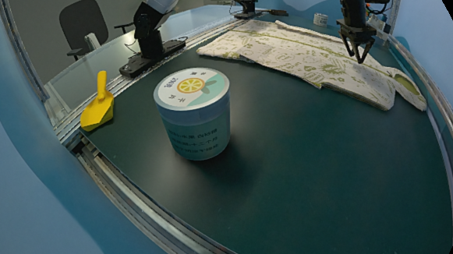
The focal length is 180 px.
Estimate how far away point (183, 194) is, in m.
0.192
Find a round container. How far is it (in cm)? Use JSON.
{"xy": [207, 132], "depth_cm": 18.4}
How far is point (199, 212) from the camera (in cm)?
17.8
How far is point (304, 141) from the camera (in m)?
0.231
